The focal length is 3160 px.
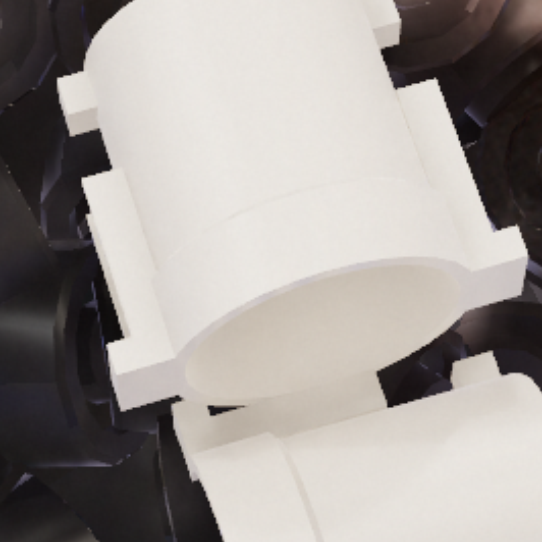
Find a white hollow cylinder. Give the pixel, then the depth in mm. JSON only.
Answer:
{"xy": [320, 508], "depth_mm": 368}

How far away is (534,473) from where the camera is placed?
0.370m

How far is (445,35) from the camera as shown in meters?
0.393

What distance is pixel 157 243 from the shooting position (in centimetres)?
36.8

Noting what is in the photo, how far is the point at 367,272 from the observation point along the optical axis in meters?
0.389

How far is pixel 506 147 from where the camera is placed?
409 mm

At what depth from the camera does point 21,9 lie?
391 millimetres

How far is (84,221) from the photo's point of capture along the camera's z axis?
0.401 meters

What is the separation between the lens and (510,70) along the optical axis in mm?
404
